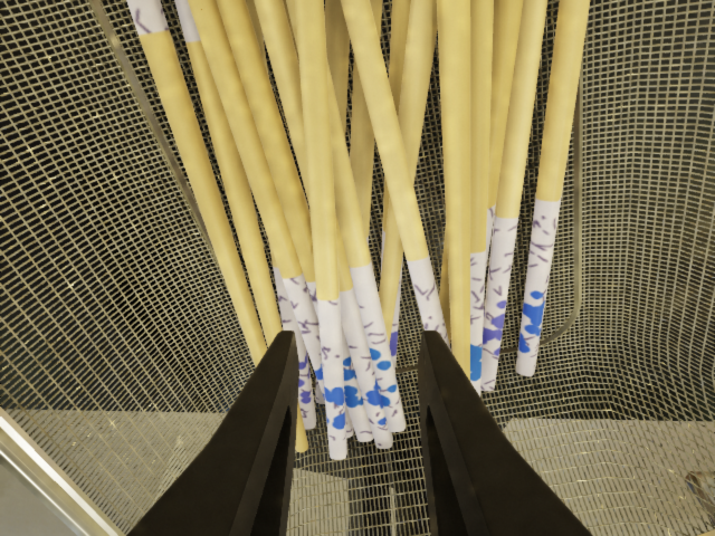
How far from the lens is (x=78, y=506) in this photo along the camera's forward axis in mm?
131

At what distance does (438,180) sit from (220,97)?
6.8 centimetres

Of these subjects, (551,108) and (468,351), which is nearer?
(551,108)

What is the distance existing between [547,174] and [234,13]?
0.09 metres

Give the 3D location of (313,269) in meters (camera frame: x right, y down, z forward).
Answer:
(-0.013, 0.001, 0.142)

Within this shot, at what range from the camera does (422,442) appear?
0.323ft

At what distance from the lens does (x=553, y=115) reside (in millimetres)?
123

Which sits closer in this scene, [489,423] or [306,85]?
[489,423]

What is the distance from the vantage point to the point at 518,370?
0.597 feet

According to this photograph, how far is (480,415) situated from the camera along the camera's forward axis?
7.3 centimetres

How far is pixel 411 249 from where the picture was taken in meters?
0.14

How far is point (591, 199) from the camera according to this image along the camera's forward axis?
0.15 m

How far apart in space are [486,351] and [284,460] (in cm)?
10.2

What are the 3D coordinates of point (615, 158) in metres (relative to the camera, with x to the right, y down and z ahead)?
(0.077, -0.033, 0.139)

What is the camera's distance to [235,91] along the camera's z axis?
0.12m

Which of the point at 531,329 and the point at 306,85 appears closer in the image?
the point at 306,85

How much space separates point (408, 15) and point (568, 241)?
0.298ft
